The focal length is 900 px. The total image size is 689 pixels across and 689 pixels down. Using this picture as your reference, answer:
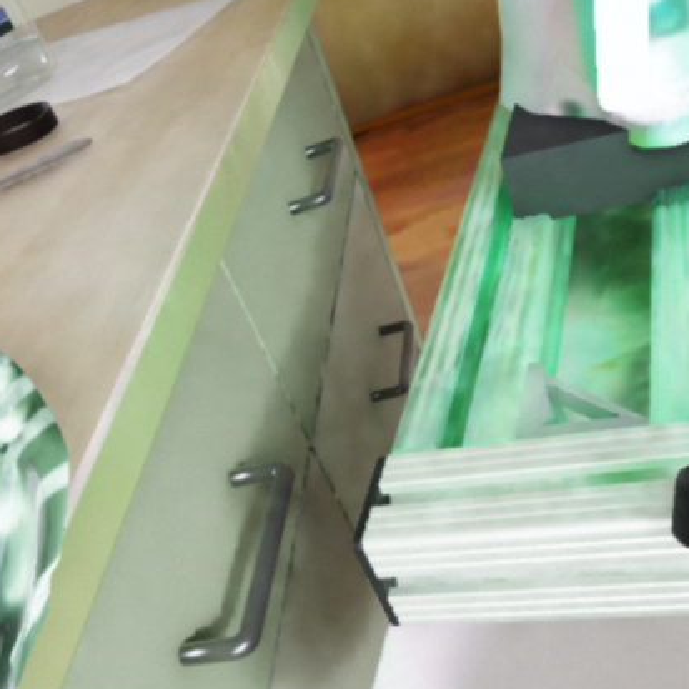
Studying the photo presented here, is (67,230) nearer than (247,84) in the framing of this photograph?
Yes

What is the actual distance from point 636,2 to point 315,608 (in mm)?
330

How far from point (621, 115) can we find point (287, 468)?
19.9cm

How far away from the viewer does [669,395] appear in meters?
0.245

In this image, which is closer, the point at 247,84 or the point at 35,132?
the point at 247,84

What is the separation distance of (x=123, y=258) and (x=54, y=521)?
0.713ft

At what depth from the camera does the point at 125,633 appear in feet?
1.009

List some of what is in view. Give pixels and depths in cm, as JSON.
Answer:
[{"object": "white paper sheet", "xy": [97, 65], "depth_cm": 70.0}]

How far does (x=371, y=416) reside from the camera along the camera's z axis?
2.373ft

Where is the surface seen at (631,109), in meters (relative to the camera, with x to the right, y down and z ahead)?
(0.101, -0.079, 0.333)

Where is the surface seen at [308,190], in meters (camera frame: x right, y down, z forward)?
(-0.026, -0.109, 0.709)

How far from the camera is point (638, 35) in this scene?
0.322 metres

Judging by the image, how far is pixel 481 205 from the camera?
382 mm

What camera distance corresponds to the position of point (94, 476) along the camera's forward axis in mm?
261

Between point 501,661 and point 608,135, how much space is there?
19.4 centimetres

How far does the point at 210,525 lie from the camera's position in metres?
0.395

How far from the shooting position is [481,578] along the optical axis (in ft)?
0.811

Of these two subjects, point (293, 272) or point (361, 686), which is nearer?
point (361, 686)
